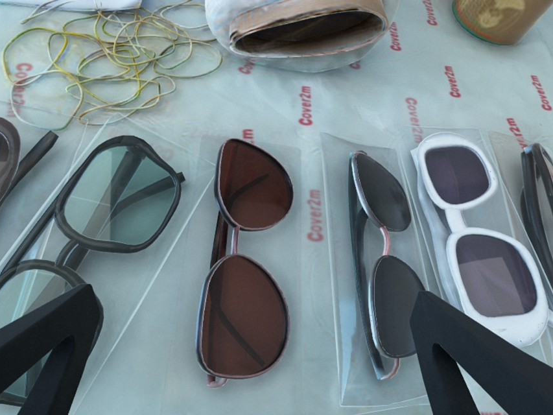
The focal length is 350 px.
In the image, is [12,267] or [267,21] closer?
[12,267]

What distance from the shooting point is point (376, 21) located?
0.816 ft

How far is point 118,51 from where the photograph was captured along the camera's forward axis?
0.861 ft

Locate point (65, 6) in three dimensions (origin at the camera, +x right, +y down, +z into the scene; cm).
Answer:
(-16.6, -15.8, 27.1)

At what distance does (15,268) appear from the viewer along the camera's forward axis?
157 mm

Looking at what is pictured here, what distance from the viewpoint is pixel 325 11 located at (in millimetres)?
225

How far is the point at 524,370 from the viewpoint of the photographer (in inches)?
2.73

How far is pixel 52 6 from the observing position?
0.27 m

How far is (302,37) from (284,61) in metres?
0.03

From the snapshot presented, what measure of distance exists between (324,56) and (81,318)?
0.835 feet

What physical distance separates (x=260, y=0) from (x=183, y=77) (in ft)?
0.25

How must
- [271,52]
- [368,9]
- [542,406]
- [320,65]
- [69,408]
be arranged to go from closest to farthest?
[542,406] < [69,408] < [368,9] < [271,52] < [320,65]

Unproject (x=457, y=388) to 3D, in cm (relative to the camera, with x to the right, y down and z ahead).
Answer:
(4.7, 4.7, 9.4)

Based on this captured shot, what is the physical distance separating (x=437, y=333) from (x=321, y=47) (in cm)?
22.1

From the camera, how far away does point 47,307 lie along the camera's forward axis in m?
0.09

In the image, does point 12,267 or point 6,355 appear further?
point 12,267

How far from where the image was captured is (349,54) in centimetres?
28.4
